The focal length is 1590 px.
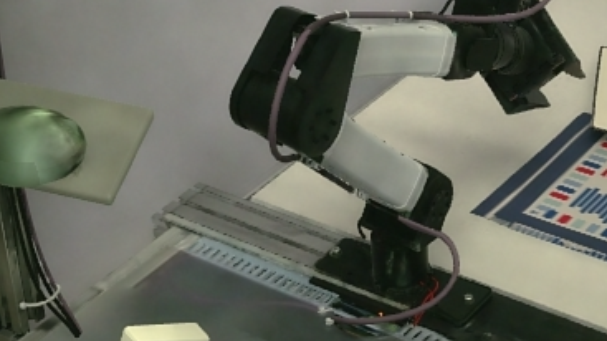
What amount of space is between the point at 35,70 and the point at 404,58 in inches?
15.48

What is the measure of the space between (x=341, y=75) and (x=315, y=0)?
59.9 cm

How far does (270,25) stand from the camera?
1.512m

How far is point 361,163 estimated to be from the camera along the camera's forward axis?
1585 millimetres

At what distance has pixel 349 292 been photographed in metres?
1.756

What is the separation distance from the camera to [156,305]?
175.9 centimetres

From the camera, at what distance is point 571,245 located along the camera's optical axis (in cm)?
180.4

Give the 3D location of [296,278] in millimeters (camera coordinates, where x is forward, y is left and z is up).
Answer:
(1789, 7, -122)

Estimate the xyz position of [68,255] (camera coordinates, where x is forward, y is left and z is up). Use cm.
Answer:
(180.9, 26.5, -9.6)

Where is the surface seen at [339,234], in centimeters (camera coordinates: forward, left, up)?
(186.3, -4.3, -7.5)

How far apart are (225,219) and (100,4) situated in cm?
32.7

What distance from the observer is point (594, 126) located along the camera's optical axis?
196.8 centimetres

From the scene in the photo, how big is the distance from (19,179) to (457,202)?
694 mm

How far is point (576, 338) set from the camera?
5.487ft

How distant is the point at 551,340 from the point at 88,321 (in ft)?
1.639

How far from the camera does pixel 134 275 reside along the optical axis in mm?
1808

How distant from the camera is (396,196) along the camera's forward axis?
1.646 m
